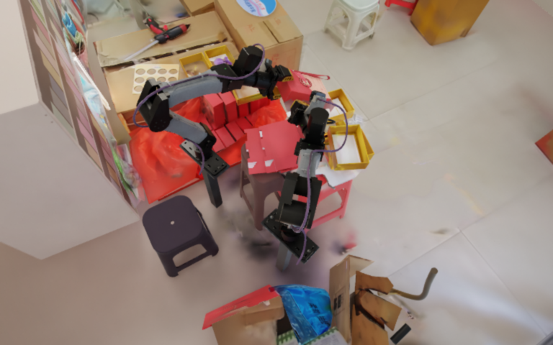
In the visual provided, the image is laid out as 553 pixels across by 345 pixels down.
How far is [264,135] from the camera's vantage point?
54.72 inches

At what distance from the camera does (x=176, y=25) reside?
1.935m

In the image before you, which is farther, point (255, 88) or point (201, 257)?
point (255, 88)

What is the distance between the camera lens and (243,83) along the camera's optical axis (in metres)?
1.111

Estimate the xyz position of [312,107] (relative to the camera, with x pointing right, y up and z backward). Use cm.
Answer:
(11.4, 20.8, -109.3)

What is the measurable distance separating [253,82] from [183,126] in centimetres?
26.8

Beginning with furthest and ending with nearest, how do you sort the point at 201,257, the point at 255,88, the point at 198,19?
1. the point at 198,19
2. the point at 255,88
3. the point at 201,257

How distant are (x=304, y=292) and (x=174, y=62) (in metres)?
1.307

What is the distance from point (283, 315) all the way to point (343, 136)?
0.710 metres

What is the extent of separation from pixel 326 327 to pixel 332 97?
91.2 centimetres

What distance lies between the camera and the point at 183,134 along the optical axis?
1.131m

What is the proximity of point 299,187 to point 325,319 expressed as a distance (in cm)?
70.3

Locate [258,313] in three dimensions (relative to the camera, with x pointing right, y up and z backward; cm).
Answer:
(-6.4, -49.5, -119.6)

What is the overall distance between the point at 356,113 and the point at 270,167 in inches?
38.82

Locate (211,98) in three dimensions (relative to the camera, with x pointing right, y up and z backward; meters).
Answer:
(-0.314, 0.359, -1.647)

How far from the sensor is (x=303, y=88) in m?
1.200

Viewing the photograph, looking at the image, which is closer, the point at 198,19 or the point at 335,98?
the point at 335,98

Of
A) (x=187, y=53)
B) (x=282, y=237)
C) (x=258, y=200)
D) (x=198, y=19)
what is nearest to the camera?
(x=282, y=237)

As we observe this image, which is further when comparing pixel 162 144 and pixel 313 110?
pixel 162 144

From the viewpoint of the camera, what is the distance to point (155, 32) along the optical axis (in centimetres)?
186.2

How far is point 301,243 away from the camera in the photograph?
3.891 ft

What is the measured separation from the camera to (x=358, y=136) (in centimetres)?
134.1

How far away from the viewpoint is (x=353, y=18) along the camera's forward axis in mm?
2184
